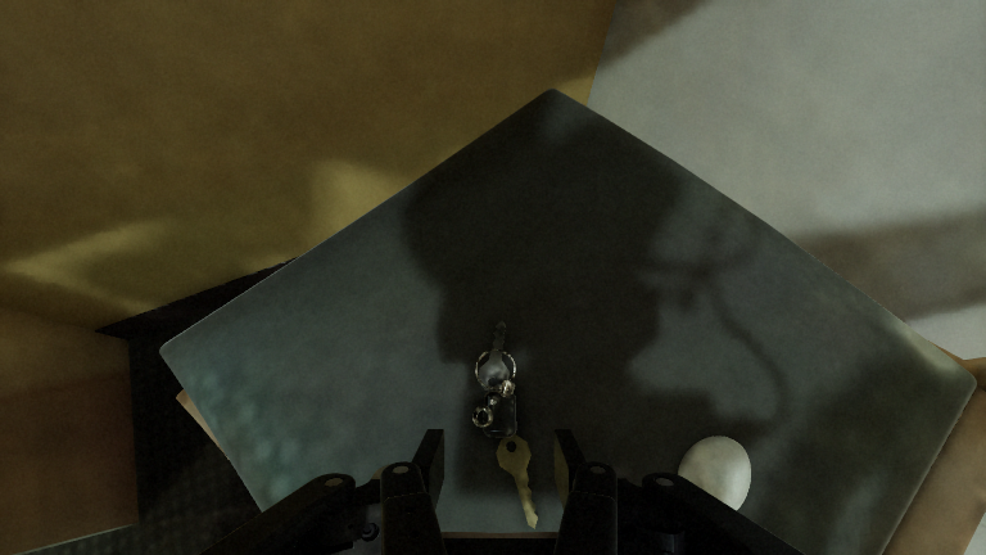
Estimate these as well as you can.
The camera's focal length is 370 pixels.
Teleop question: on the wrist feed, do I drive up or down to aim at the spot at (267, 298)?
Up, in its own frame.
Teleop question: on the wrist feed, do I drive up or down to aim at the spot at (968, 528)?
Down, in its own frame.
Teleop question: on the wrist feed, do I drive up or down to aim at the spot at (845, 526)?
Down, in its own frame.
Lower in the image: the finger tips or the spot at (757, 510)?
In the image, the spot at (757, 510) appears lower than the finger tips.
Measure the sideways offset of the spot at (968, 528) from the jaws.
288 mm right, approximately.
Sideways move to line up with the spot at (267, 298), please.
Roughly 178 mm left for the spot at (267, 298).
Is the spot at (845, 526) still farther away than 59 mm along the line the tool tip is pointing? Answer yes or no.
no
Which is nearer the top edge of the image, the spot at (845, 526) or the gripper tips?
The gripper tips are nearer the top of the image than the spot at (845, 526).
